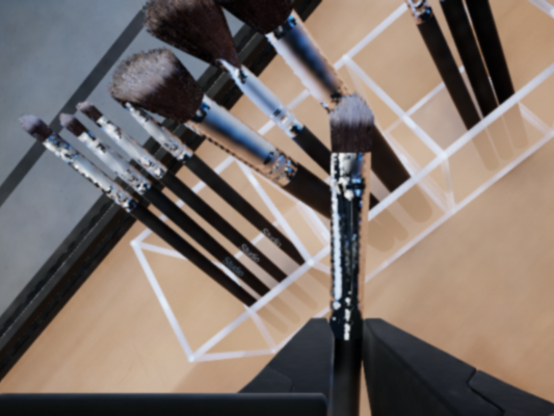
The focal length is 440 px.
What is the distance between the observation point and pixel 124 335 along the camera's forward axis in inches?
10.94

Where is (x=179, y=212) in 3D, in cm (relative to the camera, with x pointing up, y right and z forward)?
(-0.2, -4.0, 18.2)

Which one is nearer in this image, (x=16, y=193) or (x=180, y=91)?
(x=180, y=91)

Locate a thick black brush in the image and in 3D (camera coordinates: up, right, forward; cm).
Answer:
(176, 98), at (3.6, -3.3, 14.6)

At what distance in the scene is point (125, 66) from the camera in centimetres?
14.7

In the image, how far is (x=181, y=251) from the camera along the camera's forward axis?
19.0 cm

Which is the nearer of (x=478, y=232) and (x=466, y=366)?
(x=466, y=366)

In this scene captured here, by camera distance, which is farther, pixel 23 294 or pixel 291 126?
pixel 23 294

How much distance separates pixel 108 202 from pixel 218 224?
13.2 cm

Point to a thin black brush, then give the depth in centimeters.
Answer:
(187, 199), 17.9 centimeters

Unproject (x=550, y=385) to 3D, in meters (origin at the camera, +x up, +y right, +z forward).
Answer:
(-0.075, 0.116, 0.184)

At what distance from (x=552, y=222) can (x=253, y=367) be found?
0.542 feet

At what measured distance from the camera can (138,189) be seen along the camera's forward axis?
172 millimetres

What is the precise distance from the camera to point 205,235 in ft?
0.62

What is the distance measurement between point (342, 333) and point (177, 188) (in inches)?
4.01

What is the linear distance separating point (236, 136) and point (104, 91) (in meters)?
1.64

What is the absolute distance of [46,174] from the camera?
5.383 feet

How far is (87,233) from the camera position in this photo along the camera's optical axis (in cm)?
29.2

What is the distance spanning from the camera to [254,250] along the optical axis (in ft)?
0.66
